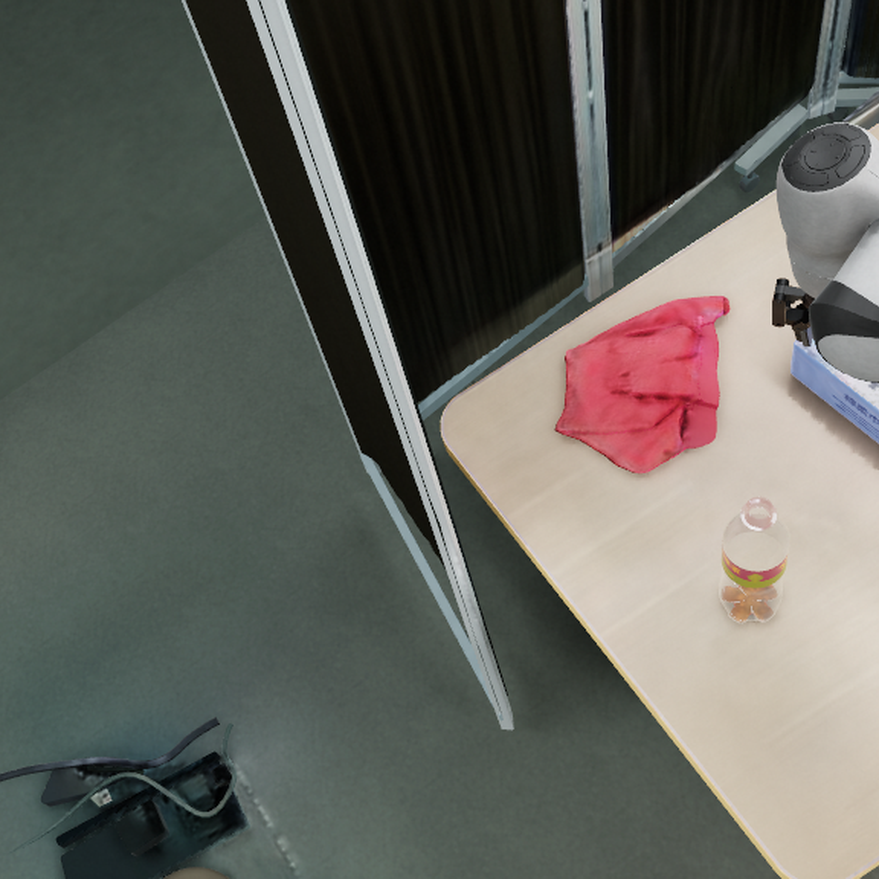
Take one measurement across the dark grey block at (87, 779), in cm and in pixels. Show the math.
Real size ≈ 13.4 cm
Endpoints: (44, 790), (121, 772)
Size in the image = sqrt((121 - 44)^2 + (790 - 772)^2) = 79 px
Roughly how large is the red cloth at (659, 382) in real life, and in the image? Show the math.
Real size ≈ 17.5 cm
Endpoints: (566, 372), (718, 389)
Size in the image = sqrt((718 - 566)^2 + (389 - 372)^2) = 153 px
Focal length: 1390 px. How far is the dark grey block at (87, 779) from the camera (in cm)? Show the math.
Depth = focal length * real size / size in the image = 1390 * 13.4 / 79 = 235.8 cm
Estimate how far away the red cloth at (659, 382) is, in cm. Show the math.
Depth = focal length * real size / size in the image = 1390 * 17.5 / 153 = 159.0 cm
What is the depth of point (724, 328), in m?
1.675
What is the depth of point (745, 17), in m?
2.093
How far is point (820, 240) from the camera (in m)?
1.178
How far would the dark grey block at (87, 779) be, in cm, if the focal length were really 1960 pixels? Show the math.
Depth = focal length * real size / size in the image = 1960 * 13.4 / 79 = 332.5 cm
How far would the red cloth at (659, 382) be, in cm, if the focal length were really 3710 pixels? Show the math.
Depth = focal length * real size / size in the image = 3710 * 17.5 / 153 = 424.3 cm
